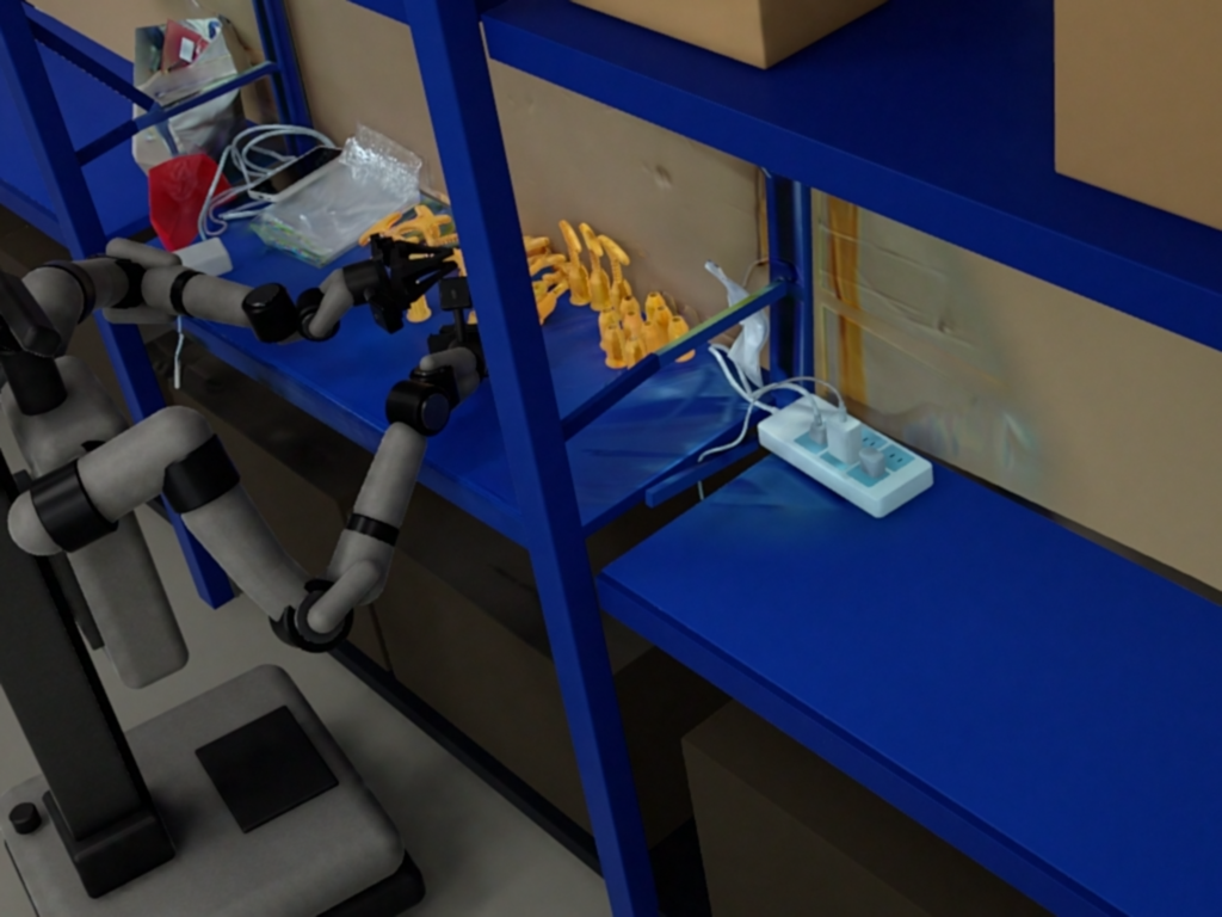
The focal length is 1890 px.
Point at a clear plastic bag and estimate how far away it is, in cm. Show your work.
Position in the image: (316, 233)
Opposite edges: (289, 254), (405, 148)
Size in pixels = sqrt((405 - 289)**2 + (254 - 148)**2) = 157 px
Physical size ~ 24.8 cm
Depth = focal length * physical size / size in pixels = 1890 * 24.8 / 157 = 298.5 cm
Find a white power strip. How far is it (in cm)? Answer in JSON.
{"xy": [881, 499], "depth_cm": 214.7}
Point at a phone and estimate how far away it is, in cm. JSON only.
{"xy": [314, 166], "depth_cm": 300.5}
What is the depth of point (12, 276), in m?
2.256
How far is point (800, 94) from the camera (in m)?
1.522
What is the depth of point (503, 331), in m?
1.939
